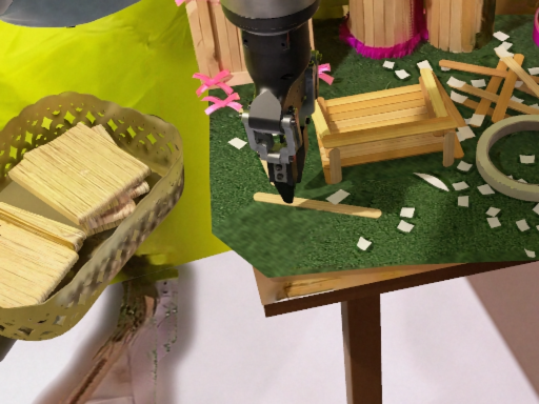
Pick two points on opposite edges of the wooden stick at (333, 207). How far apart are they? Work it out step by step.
True span: about 11.0 cm
Edges: (253, 196), (381, 214)
Apparent span = sqrt((381 - 253)^2 + (214 - 196)^2) = 129 px
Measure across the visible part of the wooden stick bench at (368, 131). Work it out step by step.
True span: about 11.5 cm
Edges: (318, 142), (449, 114)
Apparent span = sqrt((449 - 318)^2 + (142 - 114)^2) = 134 px
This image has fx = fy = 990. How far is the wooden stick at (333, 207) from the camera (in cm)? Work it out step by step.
Depth = focal length * true span / apparent span = 990 * 11.0 / 129 = 84.4 cm
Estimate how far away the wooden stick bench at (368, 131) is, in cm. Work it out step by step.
Depth = focal length * true span / apparent span = 990 * 11.5 / 134 = 85.0 cm
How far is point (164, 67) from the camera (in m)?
1.061
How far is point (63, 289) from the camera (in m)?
0.833
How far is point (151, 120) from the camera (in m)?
0.985
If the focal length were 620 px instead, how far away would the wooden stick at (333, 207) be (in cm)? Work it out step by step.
Depth = focal length * true span / apparent span = 620 * 11.0 / 129 = 52.9 cm
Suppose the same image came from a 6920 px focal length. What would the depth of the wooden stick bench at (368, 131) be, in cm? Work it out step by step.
Depth = focal length * true span / apparent span = 6920 * 11.5 / 134 = 593.9 cm
